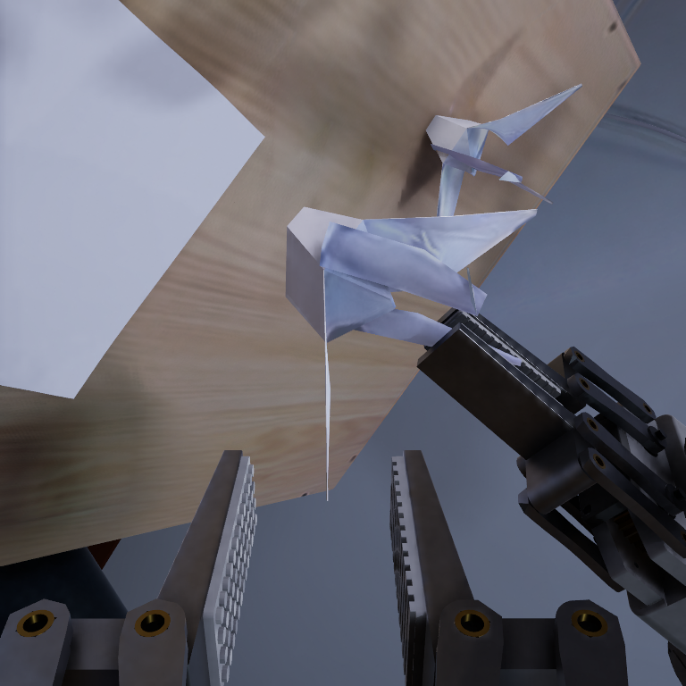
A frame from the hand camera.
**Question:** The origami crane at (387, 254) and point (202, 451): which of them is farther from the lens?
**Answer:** point (202, 451)

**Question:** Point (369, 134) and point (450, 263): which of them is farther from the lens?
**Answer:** point (369, 134)

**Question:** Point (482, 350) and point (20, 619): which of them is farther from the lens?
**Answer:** point (482, 350)

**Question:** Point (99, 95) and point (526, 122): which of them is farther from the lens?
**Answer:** point (526, 122)

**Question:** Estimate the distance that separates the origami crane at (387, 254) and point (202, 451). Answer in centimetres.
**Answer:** 40.1 cm

